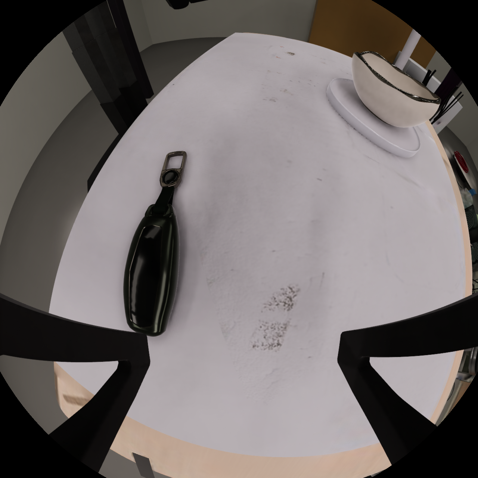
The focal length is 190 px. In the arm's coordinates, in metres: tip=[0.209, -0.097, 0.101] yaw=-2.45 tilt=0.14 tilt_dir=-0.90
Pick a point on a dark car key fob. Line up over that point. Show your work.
Dark car key fob: at (140, 286)
Where the gripper would land: (242, 326)
Error right in the picture ~ -0.067 m
Error up in the picture ~ 0.026 m
Picture right, in the arm's axes = (cos(yaw), sin(yaw)) = (cos(-2.45), sin(-2.45)) = (-0.770, -0.638)
Picture up, in the arm's axes = (-sin(yaw), cos(yaw)) = (0.638, -0.770)
Move = error right * picture right + error up * picture up = -0.067 * (-0.770, -0.638) + 0.026 * (0.638, -0.770) = (0.068, 0.023) m
Target = tip + move = (0.209, -0.097) + (0.068, 0.023) = (0.277, -0.074) m
Distance to move = sqrt(0.068**2 + 0.023**2) = 0.072 m
Already lined up (within 0.02 m)? 0.072 >= 0.02, so no
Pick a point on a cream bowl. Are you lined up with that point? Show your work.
Cream bowl: at (388, 93)
Where the gripper would land: (242, 326)
Error right in the picture ~ 0.165 m
Error up in the picture ~ 0.213 m
Picture right, in the arm's axes = (cos(yaw), sin(yaw)) = (cos(-2.45), sin(-2.45)) = (-0.770, -0.638)
Picture up, in the arm's axes = (-sin(yaw), cos(yaw)) = (0.638, -0.770)
Move = error right * picture right + error up * picture up = 0.165 * (-0.770, -0.638) + 0.213 * (0.638, -0.770) = (0.009, -0.269) m
Target = tip + move = (0.209, -0.097) + (0.009, -0.269) = (0.218, -0.366) m
Distance to move = sqrt(0.009**2 + (-0.269)**2) = 0.269 m
Lined up (within 0.02 m)? 0.269 >= 0.02, so no
